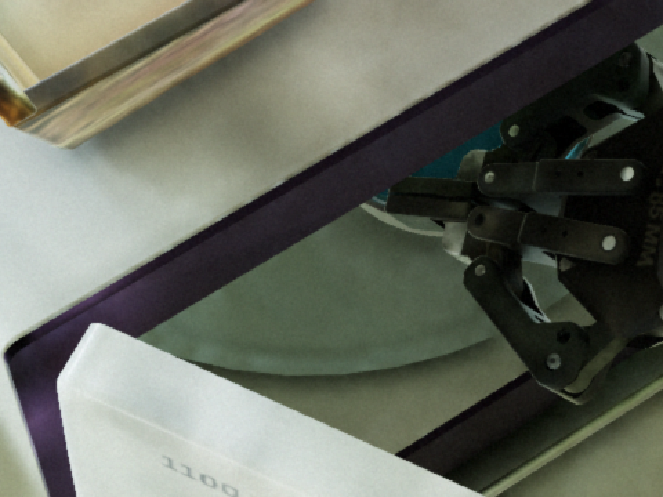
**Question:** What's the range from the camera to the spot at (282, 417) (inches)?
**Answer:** approximately 26.8 inches

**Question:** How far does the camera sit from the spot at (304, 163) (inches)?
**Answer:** approximately 28.3 inches

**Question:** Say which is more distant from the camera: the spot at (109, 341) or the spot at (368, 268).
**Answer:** the spot at (368, 268)

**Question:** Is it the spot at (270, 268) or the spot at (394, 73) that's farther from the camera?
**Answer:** the spot at (270, 268)

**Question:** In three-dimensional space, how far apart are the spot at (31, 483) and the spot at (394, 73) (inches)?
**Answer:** approximately 7.4 inches

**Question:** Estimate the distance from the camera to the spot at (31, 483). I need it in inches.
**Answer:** approximately 31.8 inches

